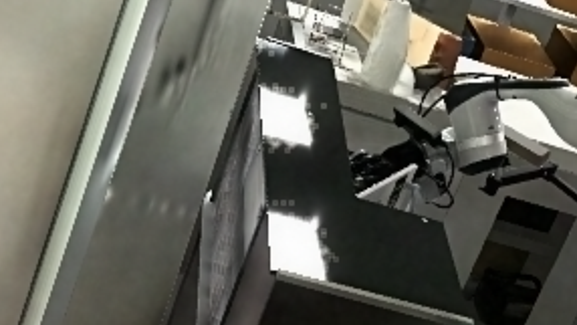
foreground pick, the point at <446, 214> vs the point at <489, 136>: the point at <489, 136>
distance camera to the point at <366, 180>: 2.55 m
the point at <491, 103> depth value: 2.57 m
